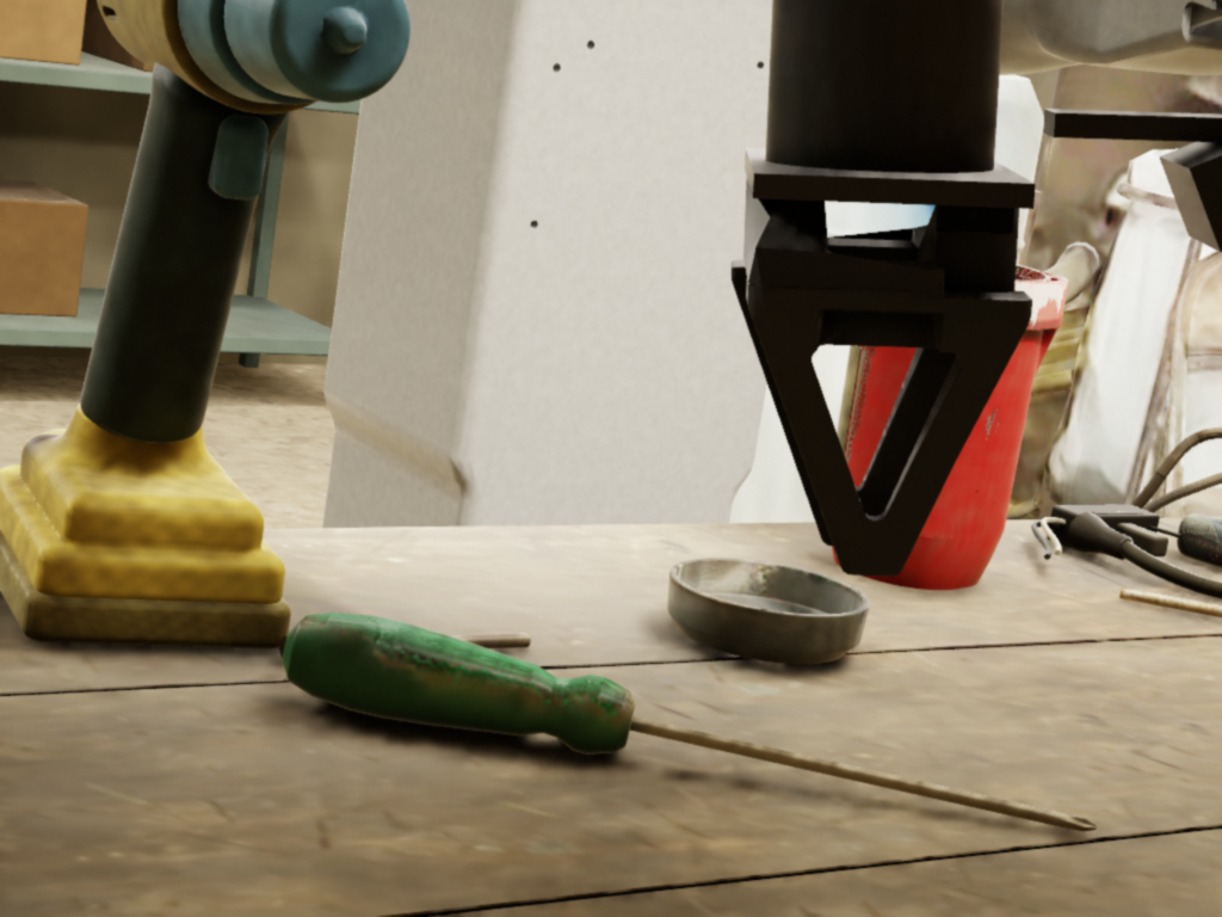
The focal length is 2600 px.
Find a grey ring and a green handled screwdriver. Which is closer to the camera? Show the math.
Grey ring: at (750, 610), depth ≈ 77.8 cm
Green handled screwdriver: at (346, 656), depth ≈ 67.2 cm
Depths: 67.2 < 77.8
Closer to the camera: green handled screwdriver
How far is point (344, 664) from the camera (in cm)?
67.2
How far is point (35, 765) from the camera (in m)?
0.611
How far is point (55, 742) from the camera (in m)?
0.629
